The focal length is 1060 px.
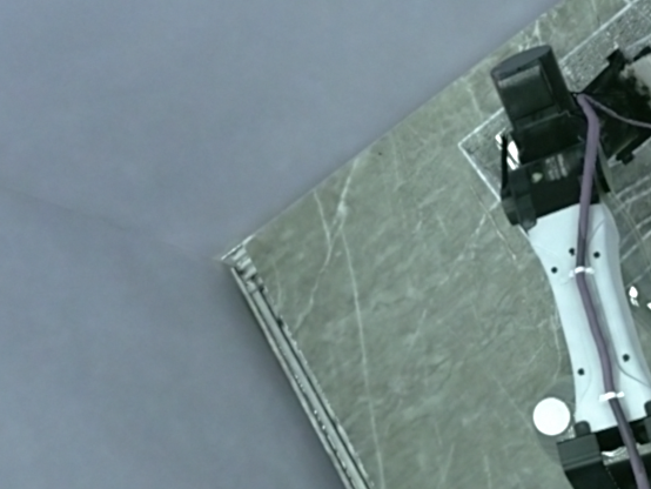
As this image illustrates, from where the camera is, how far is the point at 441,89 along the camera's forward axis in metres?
1.29

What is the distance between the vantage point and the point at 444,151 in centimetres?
125.0

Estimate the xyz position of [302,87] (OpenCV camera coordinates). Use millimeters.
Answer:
(-23, -168, 1154)

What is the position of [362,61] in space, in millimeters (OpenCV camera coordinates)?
(42, -198, 1168)

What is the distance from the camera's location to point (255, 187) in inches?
50.10

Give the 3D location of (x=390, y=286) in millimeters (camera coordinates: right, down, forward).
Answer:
(78, 50, 1246)

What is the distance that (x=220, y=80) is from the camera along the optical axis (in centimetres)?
107.3

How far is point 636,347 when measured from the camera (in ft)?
2.49

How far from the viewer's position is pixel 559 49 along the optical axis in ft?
3.98

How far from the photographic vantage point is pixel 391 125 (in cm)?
130.2

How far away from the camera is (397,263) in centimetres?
124.8

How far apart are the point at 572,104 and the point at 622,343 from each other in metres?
0.24

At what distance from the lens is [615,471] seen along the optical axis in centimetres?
77.6
